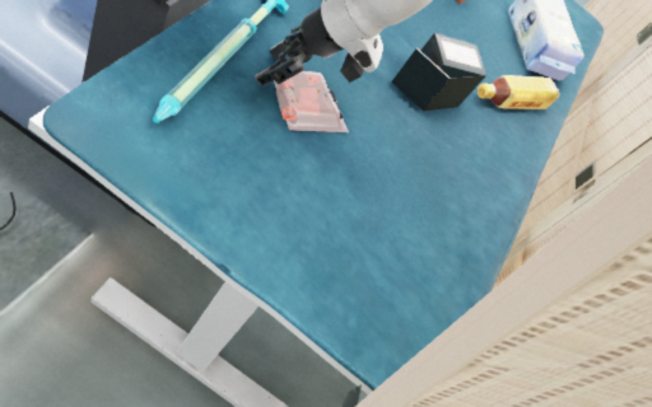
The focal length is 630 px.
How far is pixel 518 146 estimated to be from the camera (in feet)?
4.31

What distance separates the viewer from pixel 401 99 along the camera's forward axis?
123.3cm

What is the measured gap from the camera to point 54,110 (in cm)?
89.3

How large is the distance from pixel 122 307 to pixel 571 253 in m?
1.32

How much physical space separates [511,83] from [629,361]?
89.1 centimetres

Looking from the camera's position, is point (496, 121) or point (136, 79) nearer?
point (136, 79)

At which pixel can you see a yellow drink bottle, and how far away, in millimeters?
(506, 97), 1320 millimeters

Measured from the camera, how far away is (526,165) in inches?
50.83

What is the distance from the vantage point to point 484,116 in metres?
1.32

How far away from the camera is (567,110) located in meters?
1.47

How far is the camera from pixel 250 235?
3.021 feet

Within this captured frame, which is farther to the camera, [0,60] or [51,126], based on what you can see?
[0,60]

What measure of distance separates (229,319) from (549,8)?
1030mm

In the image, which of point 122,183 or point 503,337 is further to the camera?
point 122,183

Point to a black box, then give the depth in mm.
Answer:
(429, 80), 1195 mm

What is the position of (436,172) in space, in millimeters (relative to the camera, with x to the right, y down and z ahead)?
(202, -57, 1164)

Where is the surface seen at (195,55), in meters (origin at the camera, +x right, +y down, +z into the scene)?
(-0.219, -0.249, 1.064)

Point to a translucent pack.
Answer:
(299, 92)

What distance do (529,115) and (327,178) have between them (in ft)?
1.92

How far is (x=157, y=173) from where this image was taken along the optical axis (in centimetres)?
91.0
